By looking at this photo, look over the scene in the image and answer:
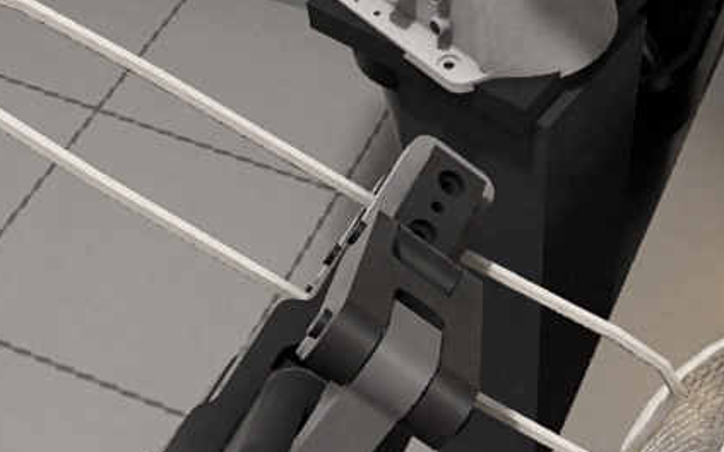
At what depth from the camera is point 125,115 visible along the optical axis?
192.2cm

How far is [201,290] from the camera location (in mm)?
1714

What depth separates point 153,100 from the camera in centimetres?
193.9

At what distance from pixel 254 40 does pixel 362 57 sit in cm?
66.8

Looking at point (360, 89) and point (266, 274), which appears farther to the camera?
point (360, 89)

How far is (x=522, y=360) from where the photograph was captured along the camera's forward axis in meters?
1.138

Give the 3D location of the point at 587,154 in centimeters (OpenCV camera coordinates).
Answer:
(18.3, -5.8, 96.6)

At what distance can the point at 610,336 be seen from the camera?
0.918 ft

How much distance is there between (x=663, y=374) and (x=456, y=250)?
0.224ft

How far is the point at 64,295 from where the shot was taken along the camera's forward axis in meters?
1.721

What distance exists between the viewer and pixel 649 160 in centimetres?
134.9

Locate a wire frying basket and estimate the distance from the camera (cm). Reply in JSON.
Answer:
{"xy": [675, 391], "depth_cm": 29.1}

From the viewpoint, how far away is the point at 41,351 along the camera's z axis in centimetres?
166.6

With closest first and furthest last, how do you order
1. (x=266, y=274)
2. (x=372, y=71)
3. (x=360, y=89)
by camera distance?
(x=266, y=274)
(x=372, y=71)
(x=360, y=89)

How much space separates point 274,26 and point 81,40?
70.96 inches

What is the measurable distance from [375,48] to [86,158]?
3.432ft

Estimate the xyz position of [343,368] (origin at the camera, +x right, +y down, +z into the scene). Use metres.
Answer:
(-0.003, 0.021, 0.172)

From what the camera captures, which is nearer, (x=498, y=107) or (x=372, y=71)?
(x=498, y=107)
